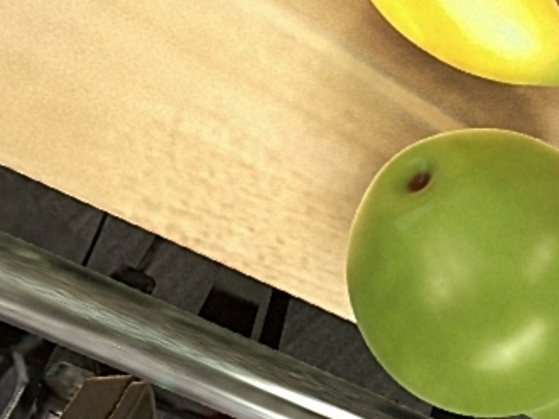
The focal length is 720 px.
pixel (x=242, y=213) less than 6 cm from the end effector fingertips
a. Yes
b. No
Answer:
b. No
